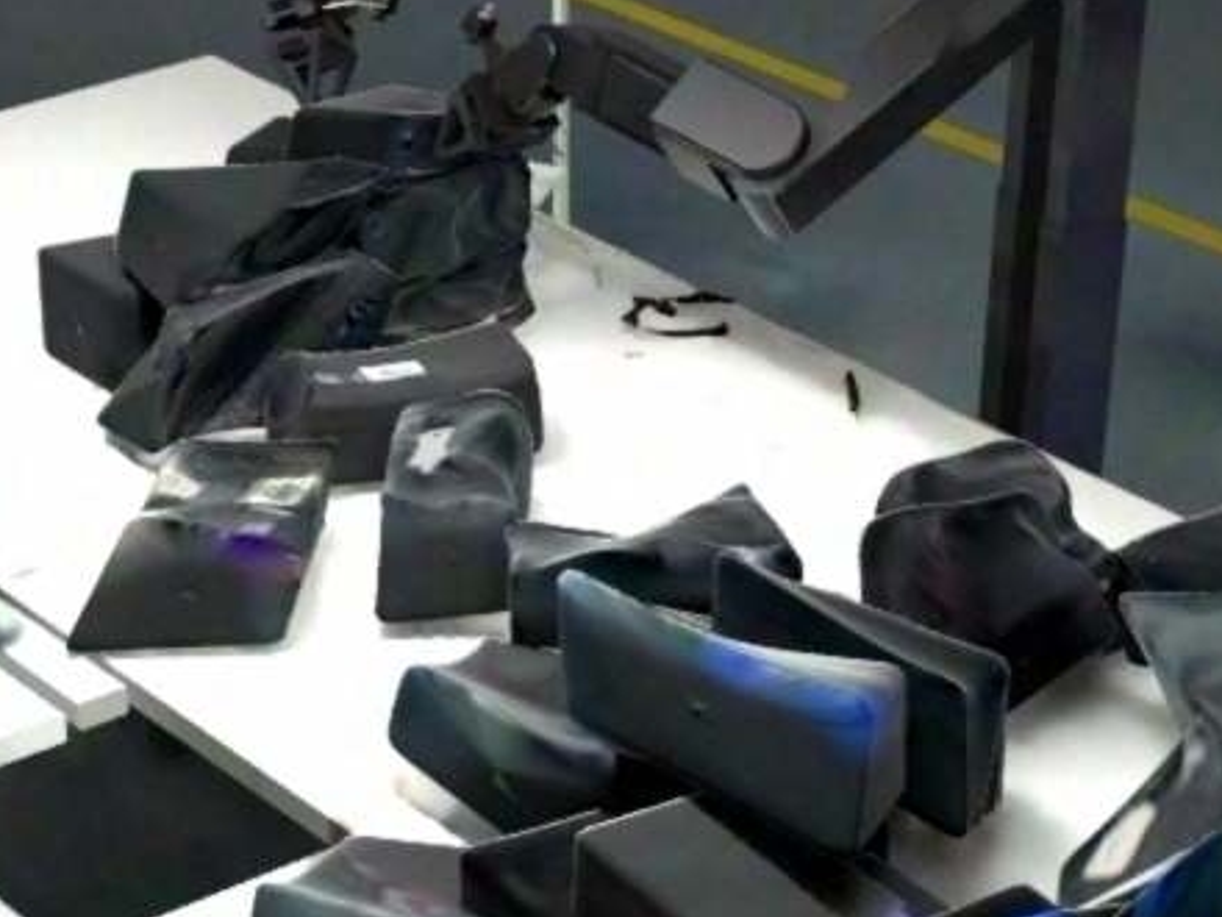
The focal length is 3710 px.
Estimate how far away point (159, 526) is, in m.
3.384
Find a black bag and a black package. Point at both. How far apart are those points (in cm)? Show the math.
Black bag: at (170, 384), depth ≈ 363.9 cm
Black package: at (187, 573), depth ≈ 337.4 cm
Gap in the image plane ≈ 21.7 cm
Depth gap = 363.9 - 337.4 = 26.5 cm
Total distance = √(gap in the image plane² + depth gap²) = √(21.7² + 26.5²) = 34.3 cm
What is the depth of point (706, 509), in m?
3.325
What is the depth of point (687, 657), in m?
2.838
